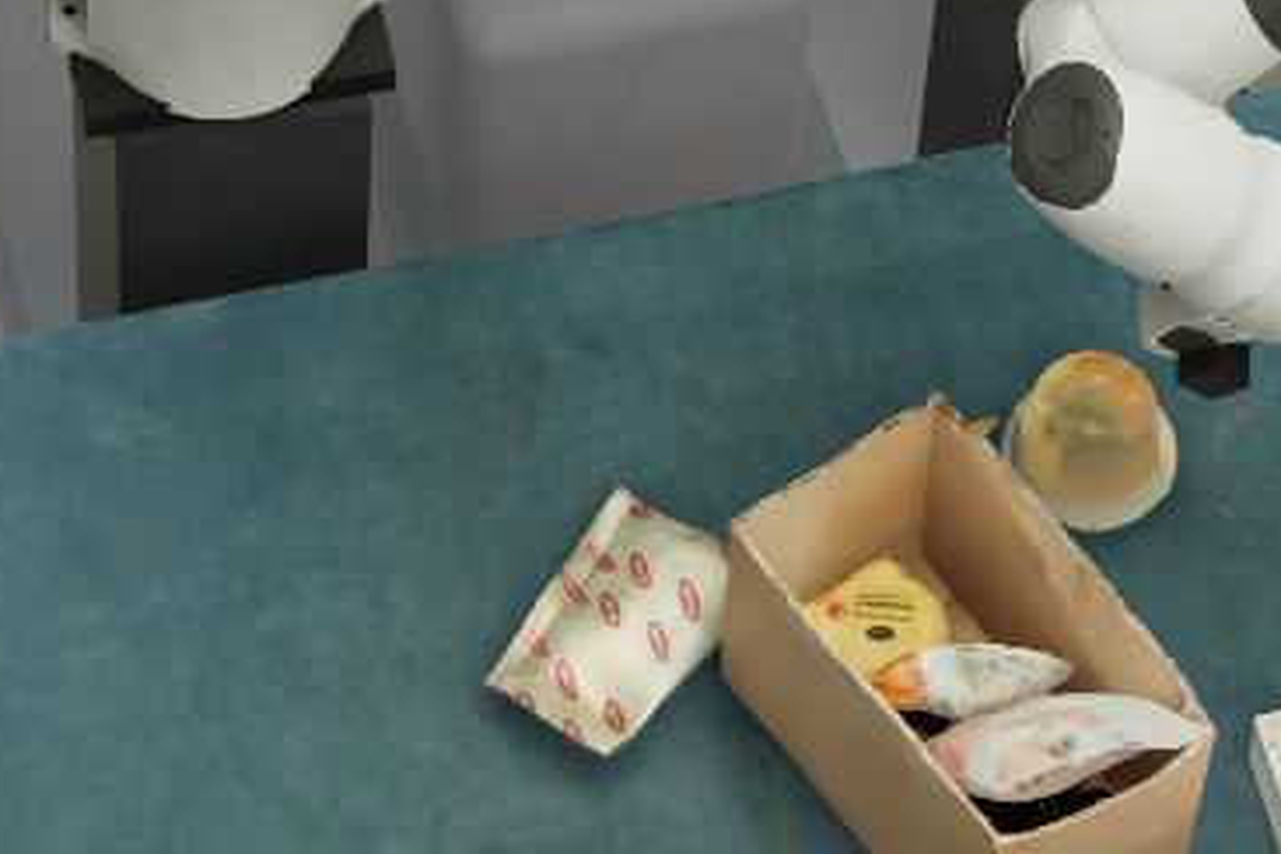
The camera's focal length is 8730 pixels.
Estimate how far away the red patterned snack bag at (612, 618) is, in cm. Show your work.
True size: about 8.9 cm
Opposite edges: (553, 579), (692, 672)
Size in pixels = sqrt((692 - 553)^2 + (672 - 579)^2) = 167 px
Distance = focal length * true size / size in pixels = 8730 * 8.9 / 167 = 465.3 cm
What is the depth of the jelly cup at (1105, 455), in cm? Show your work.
True size: about 9.1 cm
Opposite edges: (1039, 378), (1150, 508)
Size in pixels = sqrt((1150 - 1039)^2 + (508 - 378)^2) = 171 px
Distance = focal length * true size / size in pixels = 8730 * 9.1 / 171 = 464.6 cm
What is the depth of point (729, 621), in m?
4.45
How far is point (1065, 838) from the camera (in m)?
4.30
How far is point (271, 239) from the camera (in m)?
4.79
